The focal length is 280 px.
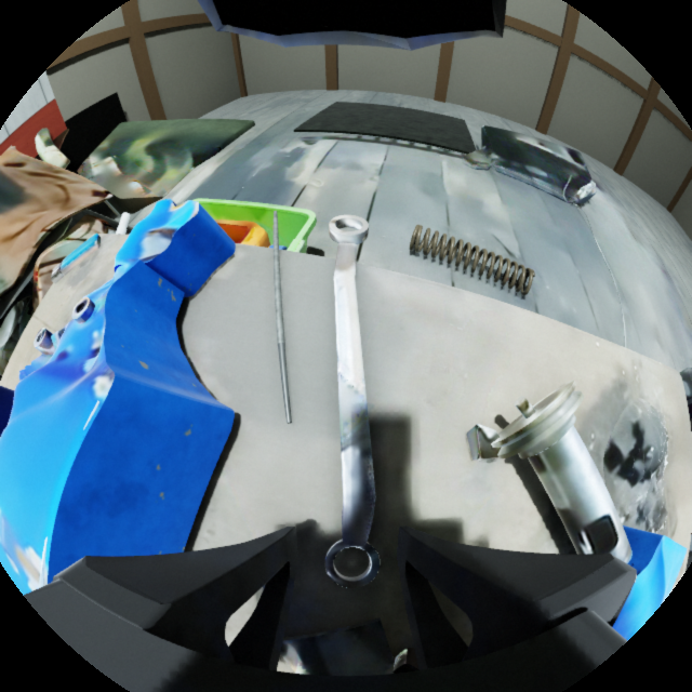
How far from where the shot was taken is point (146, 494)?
7.4 cm

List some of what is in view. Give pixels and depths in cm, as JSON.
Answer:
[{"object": "chrome ring wrench", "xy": [360, 509], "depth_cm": 9.8}, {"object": "brown coil spring", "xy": [527, 273], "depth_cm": 43.4}, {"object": "thin silver rod", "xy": [279, 307], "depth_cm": 16.1}]

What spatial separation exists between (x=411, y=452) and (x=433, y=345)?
0.06 m

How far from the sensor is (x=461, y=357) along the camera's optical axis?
0.488 ft

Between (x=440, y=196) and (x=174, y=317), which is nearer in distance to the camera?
(x=174, y=317)

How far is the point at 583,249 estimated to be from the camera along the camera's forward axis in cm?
54.0

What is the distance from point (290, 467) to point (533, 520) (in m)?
0.13

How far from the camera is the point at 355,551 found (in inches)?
4.00

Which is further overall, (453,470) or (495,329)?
(495,329)

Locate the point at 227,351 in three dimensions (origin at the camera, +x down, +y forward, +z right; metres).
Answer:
(0.003, 0.151, -0.068)

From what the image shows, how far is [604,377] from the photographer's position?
0.14 metres

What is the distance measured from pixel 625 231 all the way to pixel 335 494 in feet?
4.32

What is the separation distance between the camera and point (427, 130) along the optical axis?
2.864 ft

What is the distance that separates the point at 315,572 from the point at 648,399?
0.26m

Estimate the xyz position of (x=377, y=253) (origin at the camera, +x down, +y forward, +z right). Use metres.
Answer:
(-0.168, 0.489, 0.058)

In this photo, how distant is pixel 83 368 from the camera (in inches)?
2.91

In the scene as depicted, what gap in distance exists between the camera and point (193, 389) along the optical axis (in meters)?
0.12

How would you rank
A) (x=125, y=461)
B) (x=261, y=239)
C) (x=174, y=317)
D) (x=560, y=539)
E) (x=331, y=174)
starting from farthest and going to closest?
(x=331, y=174) > (x=261, y=239) > (x=174, y=317) > (x=560, y=539) > (x=125, y=461)
